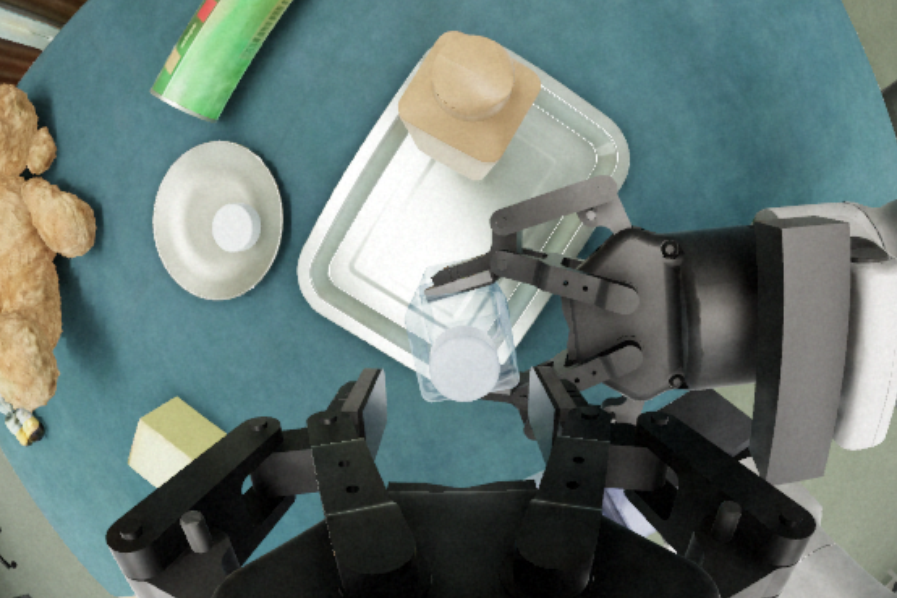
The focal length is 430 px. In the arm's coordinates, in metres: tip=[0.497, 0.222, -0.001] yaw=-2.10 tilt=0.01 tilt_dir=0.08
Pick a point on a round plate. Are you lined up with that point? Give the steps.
Round plate: pixel (212, 182)
Where the gripper would land: (457, 375)
Offset right in the image ~ -0.206 m
Offset up in the image ~ 0.099 m
Image right, in the arm's axes = (cos(yaw), sin(yaw)) = (cos(-2.10), sin(-2.10)) = (-0.505, -0.863)
Image up, in the arm's axes = (-sin(yaw), cos(yaw)) = (0.863, -0.505)
Move = offset right * image right + offset up * image up = -0.206 * (-0.505, -0.863) + 0.099 * (0.863, -0.505) = (0.189, 0.128) m
New position = tip + move = (0.497, 0.222) + (0.189, 0.128) = (0.686, 0.350) m
Distance to move = sqrt(0.189**2 + 0.128**2) = 0.228 m
Lined up (within 0.02 m)? 0.228 >= 0.02, so no
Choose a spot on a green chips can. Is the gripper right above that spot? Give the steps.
Green chips can: pixel (237, 0)
Where the gripper would land: (457, 375)
Offset right in the image ~ -0.158 m
Offset up in the image ~ 0.229 m
Image right, in the arm's axes = (cos(yaw), sin(yaw)) = (cos(-2.10), sin(-2.10)) = (-0.505, -0.863)
Image up, in the arm's axes = (-sin(yaw), cos(yaw)) = (0.863, -0.505)
Move = offset right * image right + offset up * image up = -0.158 * (-0.505, -0.863) + 0.229 * (0.863, -0.505) = (0.277, 0.021) m
New position = tip + move = (0.497, 0.222) + (0.277, 0.021) = (0.774, 0.243) m
Distance to move = sqrt(0.277**2 + 0.021**2) = 0.278 m
Lined up (within 0.02 m)? 0.278 >= 0.02, so no
